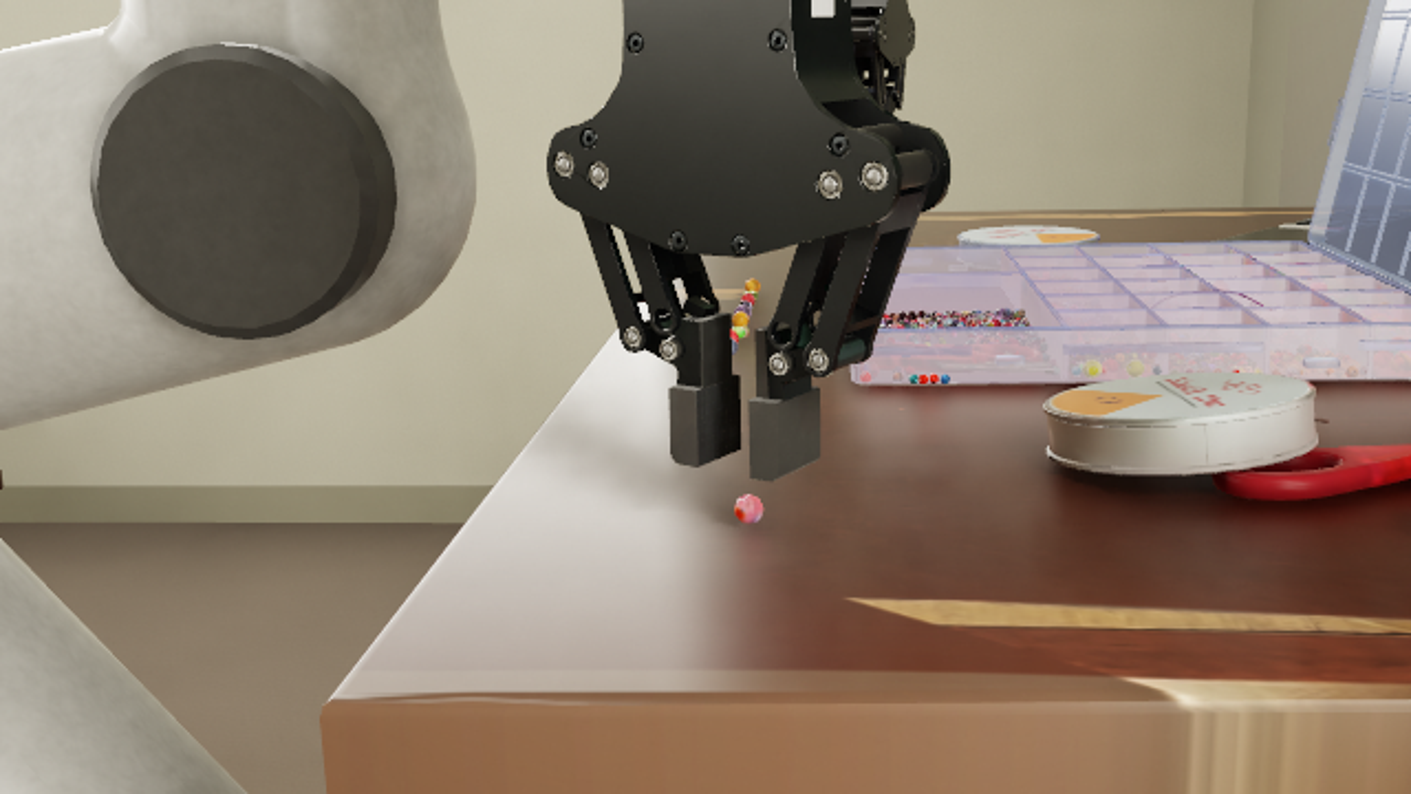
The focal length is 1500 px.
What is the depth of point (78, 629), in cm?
68.4
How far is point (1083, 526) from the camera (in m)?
0.345
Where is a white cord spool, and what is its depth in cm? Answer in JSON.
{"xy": [1257, 433], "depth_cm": 35.7}
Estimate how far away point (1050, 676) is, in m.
0.266
